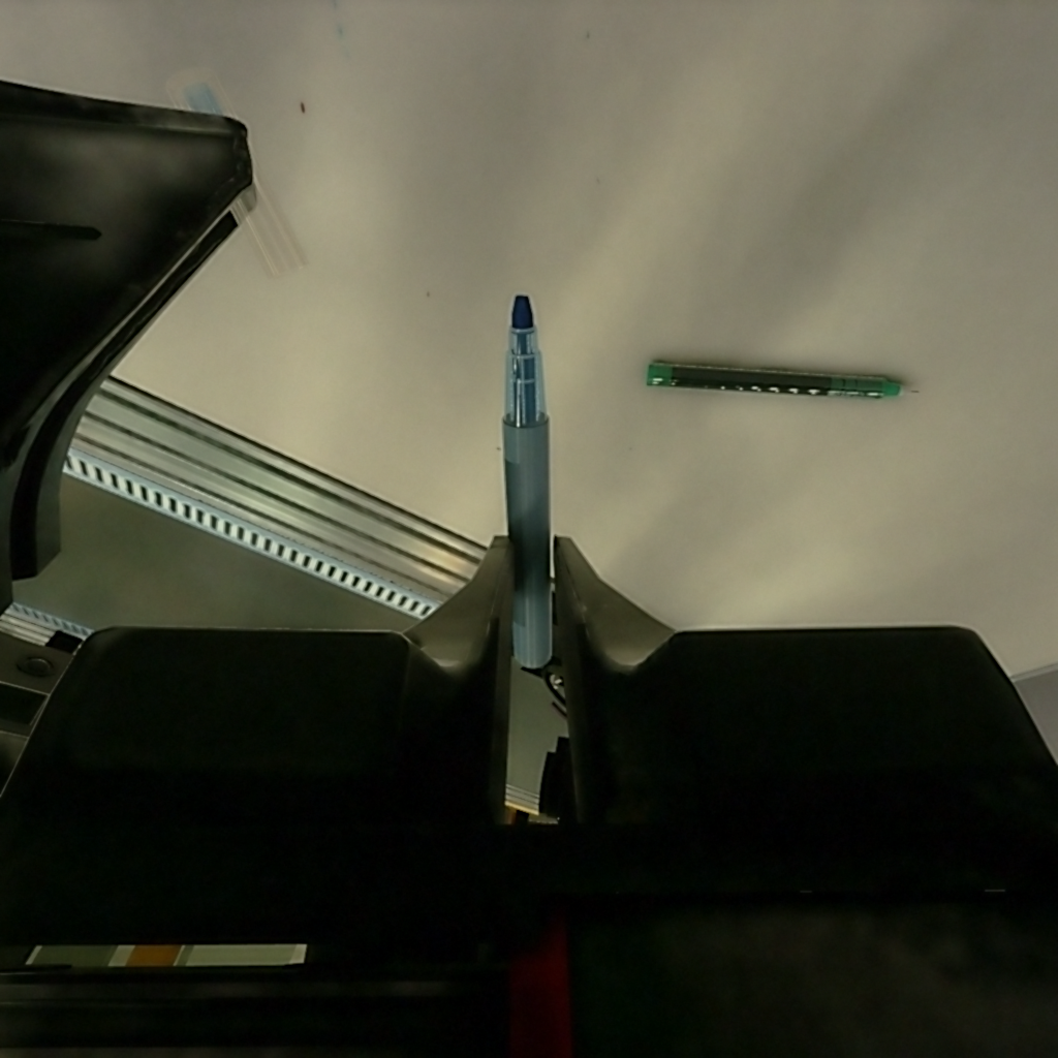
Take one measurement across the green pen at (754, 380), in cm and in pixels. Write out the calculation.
Physical size: about 12.4 cm
Edges: (646, 374), (918, 391)
Size in the image = sqrt((918 - 646)^2 + (391 - 374)^2) = 273 px
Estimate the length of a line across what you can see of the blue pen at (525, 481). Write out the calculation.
Physical size: about 1.1 cm
Edges: (504, 481), (549, 481)
Size in the image = 549 - 504 = 45 px
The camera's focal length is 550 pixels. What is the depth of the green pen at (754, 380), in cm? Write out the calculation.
Depth = focal length * physical size / size in the image = 550 * 12.4 / 273 = 25.0 cm
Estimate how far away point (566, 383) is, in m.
0.288
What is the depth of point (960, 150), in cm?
19.0
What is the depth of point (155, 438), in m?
0.377
